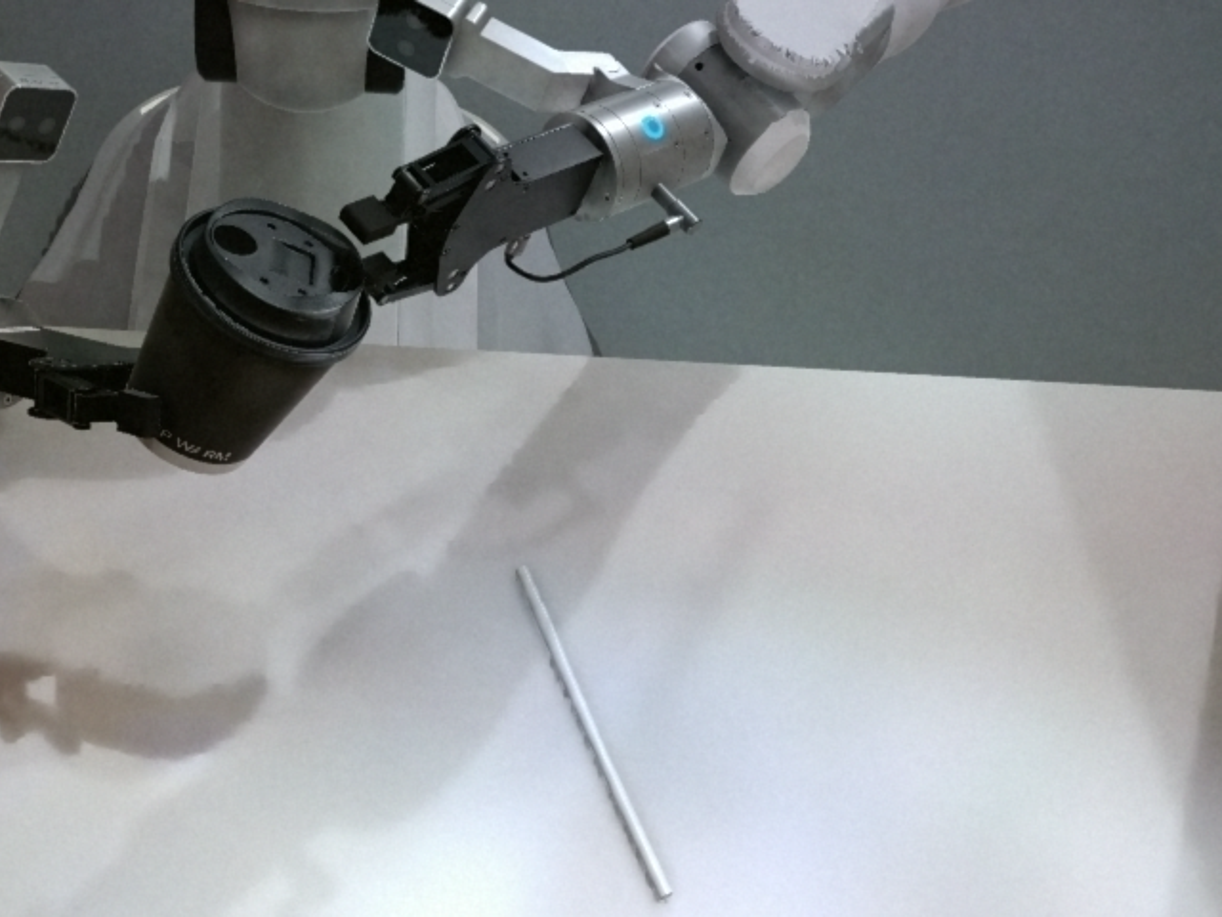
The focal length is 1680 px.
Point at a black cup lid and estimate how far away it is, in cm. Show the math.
Location: (314, 304)
Endpoints: (178, 233), (368, 327)
Span in the image = sqrt((368 - 178)^2 + (327 - 233)^2) = 212 px
Actual span ≈ 8.9 cm
Distance from the camera = focal length * actual span / span in the image = 1680 * 8.9 / 212 = 70.5 cm
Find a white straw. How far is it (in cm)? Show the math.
Location: (564, 671)
Endpoints: (519, 567), (666, 897)
Span in the image = sqrt((666 - 519)^2 + (897 - 567)^2) = 361 px
Actual span ≈ 21.4 cm
Distance from the camera = focal length * actual span / span in the image = 1680 * 21.4 / 361 = 99.6 cm
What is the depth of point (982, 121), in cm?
230.5
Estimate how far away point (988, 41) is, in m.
2.404
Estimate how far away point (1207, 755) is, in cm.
102.1
